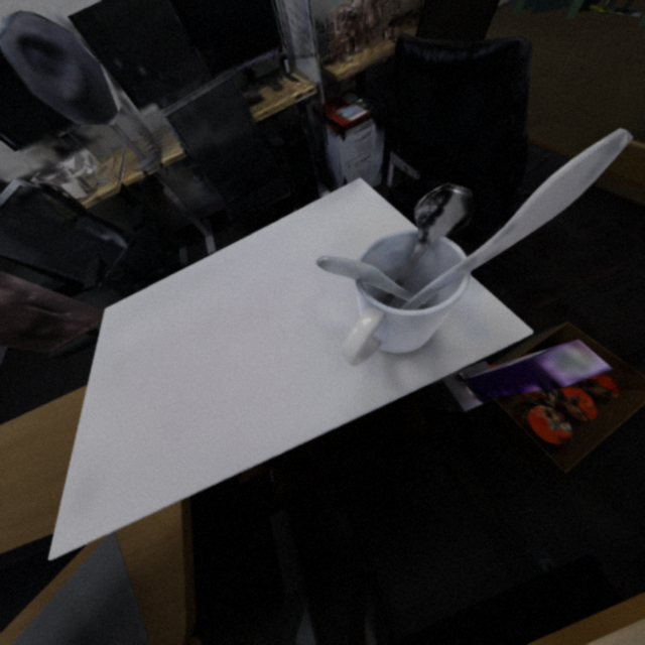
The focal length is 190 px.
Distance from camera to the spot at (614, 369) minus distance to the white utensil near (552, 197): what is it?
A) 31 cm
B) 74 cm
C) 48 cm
B
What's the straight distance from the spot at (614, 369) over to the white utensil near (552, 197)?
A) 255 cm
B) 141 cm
B
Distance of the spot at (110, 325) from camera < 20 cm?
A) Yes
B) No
B
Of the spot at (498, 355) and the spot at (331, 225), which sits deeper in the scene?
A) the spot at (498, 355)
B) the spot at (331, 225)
A
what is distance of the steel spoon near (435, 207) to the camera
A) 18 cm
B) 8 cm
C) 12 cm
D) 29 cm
C
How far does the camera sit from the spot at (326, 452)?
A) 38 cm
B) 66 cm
B
